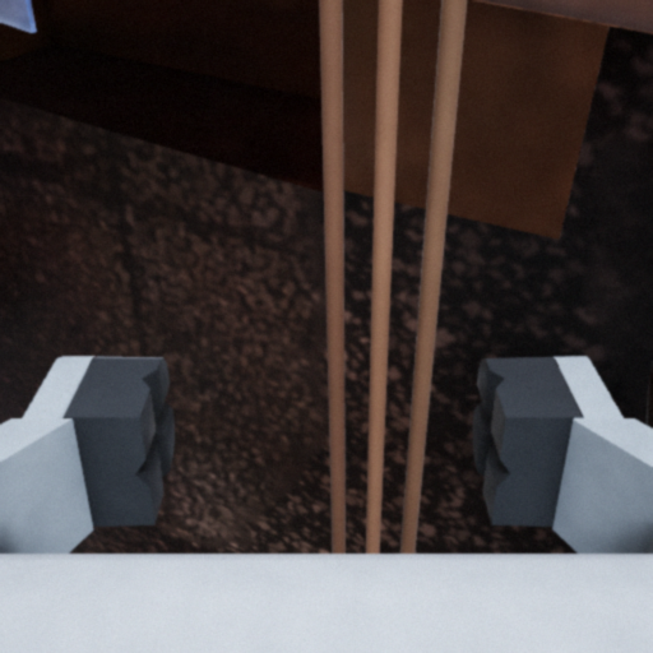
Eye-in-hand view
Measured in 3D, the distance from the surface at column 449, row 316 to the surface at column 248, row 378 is 25.7 centimetres.
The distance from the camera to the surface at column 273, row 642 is 5.6 centimetres.
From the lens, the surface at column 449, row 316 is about 65.7 centimetres away.
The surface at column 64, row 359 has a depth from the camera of 10.8 centimetres.
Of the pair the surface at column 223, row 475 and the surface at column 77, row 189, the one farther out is the surface at column 223, row 475.
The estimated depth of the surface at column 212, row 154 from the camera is 52.9 centimetres.
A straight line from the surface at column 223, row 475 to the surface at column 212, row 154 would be 51.6 centimetres long.
